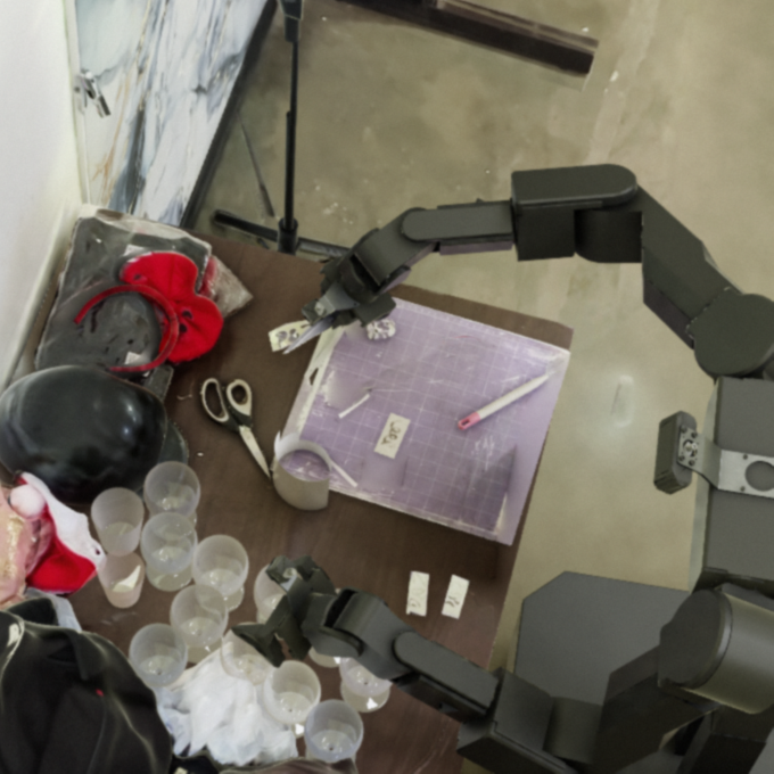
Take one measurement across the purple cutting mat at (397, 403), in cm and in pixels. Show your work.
Real size ≈ 35.4 cm
Edges: (304, 374), (541, 448)
Size in pixels = √((541 − 304)² + (448 − 374)²) = 248 px
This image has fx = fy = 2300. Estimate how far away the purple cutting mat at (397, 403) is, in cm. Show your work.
Depth = focal length × real size / size in pixels = 2300 × 35.4 / 248 = 328.3 cm
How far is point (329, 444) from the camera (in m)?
3.24
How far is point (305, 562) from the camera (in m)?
2.94
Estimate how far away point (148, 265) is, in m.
3.30
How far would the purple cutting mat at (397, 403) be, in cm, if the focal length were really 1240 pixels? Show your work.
Depth = focal length × real size / size in pixels = 1240 × 35.4 / 248 = 177.0 cm
